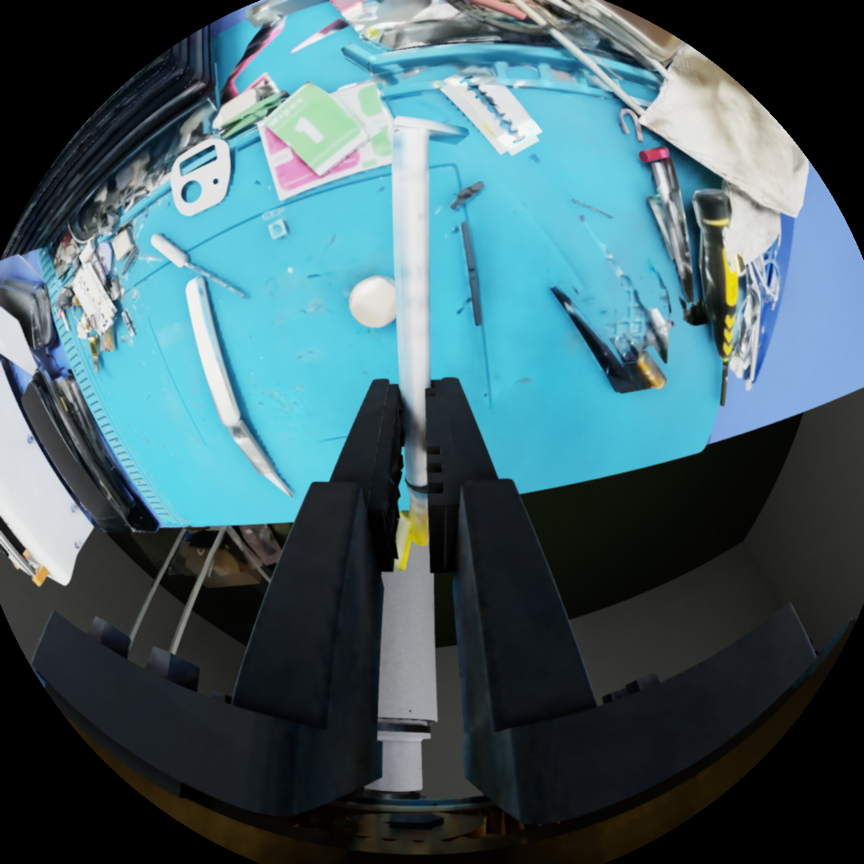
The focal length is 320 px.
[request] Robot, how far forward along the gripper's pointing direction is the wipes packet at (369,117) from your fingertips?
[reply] 6.3 cm
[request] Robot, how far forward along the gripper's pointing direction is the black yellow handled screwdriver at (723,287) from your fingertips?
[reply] 4.4 cm
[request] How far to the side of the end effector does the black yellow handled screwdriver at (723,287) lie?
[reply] 13.6 cm to the right
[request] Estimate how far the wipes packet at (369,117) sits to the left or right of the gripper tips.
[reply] 1.7 cm to the left
